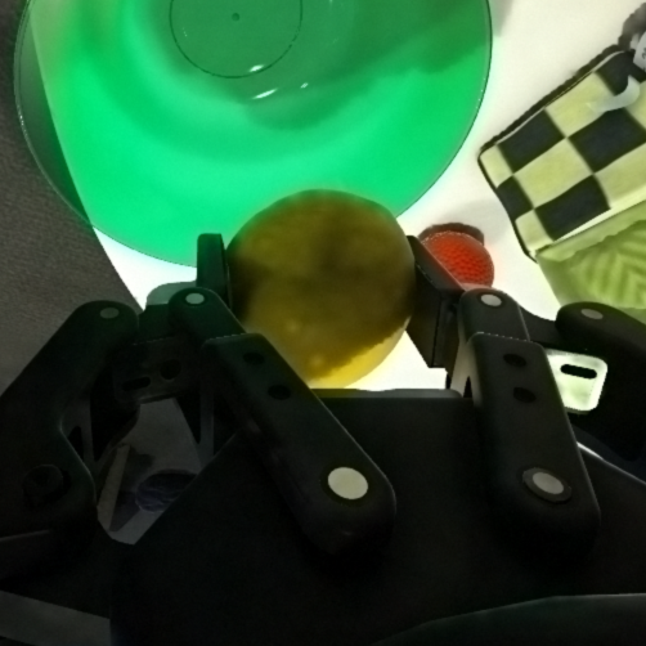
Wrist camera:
Input: Give the 3D distance separating the patterned toy block at (615, 156) and the green bowl at (252, 7).
A. 6 inches
B. 3 inches
Output: A.
Input: Give the 3D distance separating pixel (9, 156) and pixel (399, 578).
A. 49 inches
B. 28 inches
Output: A.
Input: Give the 3D distance separating pixel (12, 306) and pixel (363, 548).
A. 63 inches
B. 419 inches
C. 223 inches
D. 118 inches
Output: A.
Input: Give the 3D distance separating pixel (254, 644) and pixel (577, 418).
A. 16 inches
B. 4 inches
C. 6 inches
D. 10 inches
Output: B.
Input: i need the depth for the green bowl at (252, 7)
A. 4 inches
B. 8 inches
Output: B.
Input: the depth at the patterned toy block at (615, 156)?
A. 10 inches
B. 7 inches
C. 3 inches
D. 5 inches
Output: A.
Input: Could you estimate how far pixel (12, 306) is from the camera?
A. 34 inches
B. 56 inches
Output: B.
Input: please estimate depth for pixel (9, 156)
A. 28 inches
B. 19 inches
C. 40 inches
D. 59 inches
Output: C.
